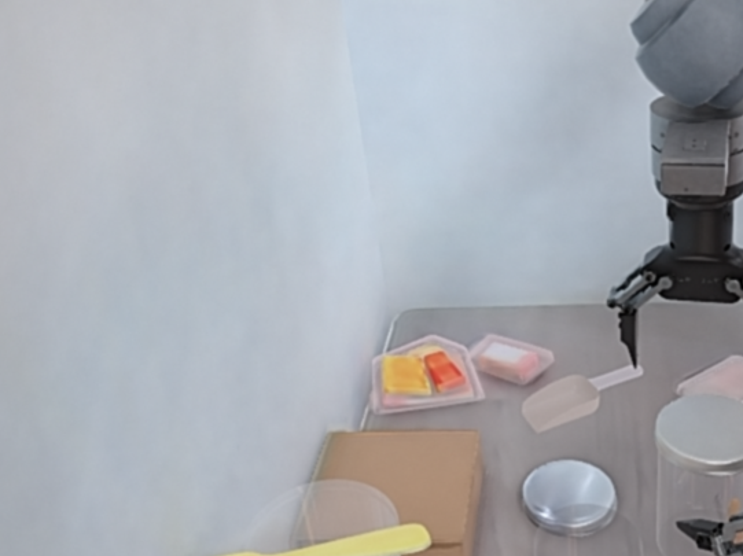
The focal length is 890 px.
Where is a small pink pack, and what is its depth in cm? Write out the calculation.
Position in the image: (496, 360)
Edges: (473, 347), (542, 370)
Apparent size = √((542 − 473)² + (370 − 347)²) = 73 px
True size ≈ 9.3 cm
Depth = focal length × true size ÷ apparent size = 890 × 9.3 ÷ 73 = 113.4 cm
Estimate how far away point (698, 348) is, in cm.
111.2
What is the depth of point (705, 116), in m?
0.650
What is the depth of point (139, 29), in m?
0.580
